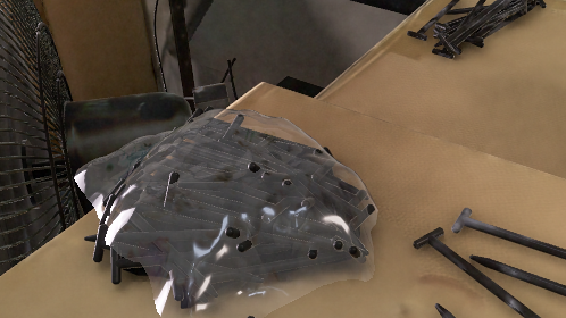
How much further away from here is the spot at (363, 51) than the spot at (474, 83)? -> 0.83m
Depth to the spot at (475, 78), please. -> 0.61m
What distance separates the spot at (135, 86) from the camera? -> 1.58m
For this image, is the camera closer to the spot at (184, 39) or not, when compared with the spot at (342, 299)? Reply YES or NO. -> NO
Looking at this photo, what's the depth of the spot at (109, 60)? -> 1.52m
